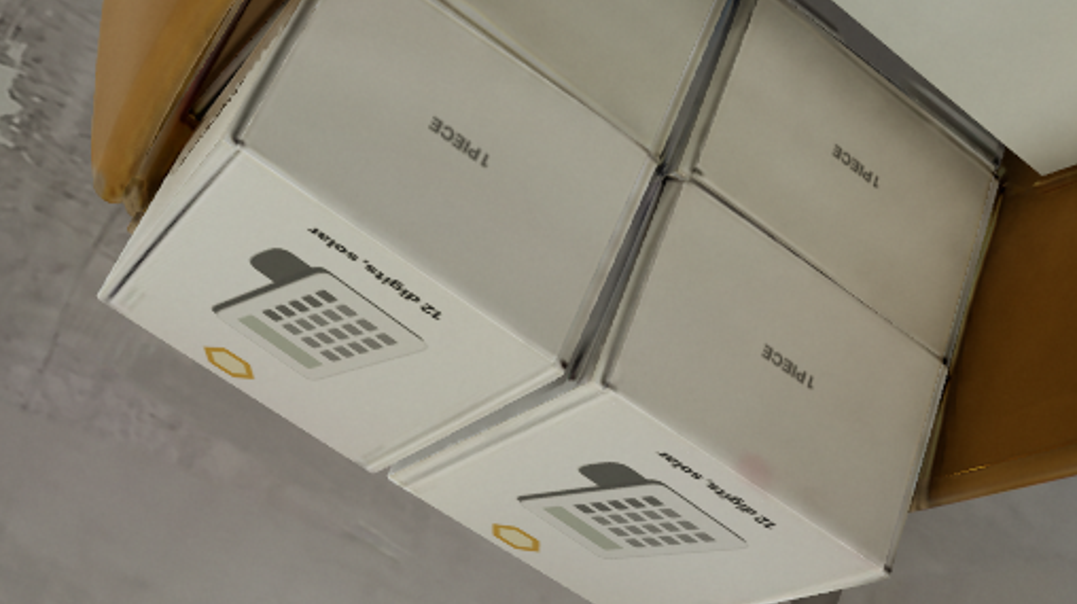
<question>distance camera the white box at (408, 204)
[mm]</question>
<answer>Relative to the camera, the white box at (408, 204) sits at a depth of 483 mm.</answer>
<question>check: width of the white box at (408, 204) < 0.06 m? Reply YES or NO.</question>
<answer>NO</answer>
